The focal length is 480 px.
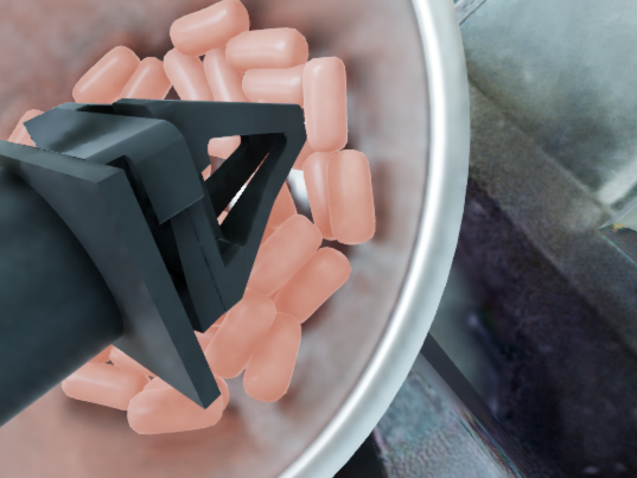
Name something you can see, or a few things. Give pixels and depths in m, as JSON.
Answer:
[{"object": "pink sausage", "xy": [330, 108], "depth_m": 0.202}]

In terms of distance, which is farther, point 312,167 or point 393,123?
point 312,167

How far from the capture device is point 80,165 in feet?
0.312

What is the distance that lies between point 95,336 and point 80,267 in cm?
2.0

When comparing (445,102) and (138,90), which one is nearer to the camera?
(445,102)

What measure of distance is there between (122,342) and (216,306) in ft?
0.095

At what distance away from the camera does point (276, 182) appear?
17.4cm

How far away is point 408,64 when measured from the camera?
14.1 cm

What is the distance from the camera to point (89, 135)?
4.82 inches

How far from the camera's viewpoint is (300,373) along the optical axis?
0.636 feet

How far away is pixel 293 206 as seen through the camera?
8.62 inches

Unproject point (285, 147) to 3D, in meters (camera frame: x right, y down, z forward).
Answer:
(-0.012, -0.034, 0.176)

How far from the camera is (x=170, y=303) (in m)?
0.104

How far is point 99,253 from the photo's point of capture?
4.17 inches

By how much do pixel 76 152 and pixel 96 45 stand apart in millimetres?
173

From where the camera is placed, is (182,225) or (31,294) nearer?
(31,294)

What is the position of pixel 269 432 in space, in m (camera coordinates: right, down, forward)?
(-0.017, 0.068, 0.165)
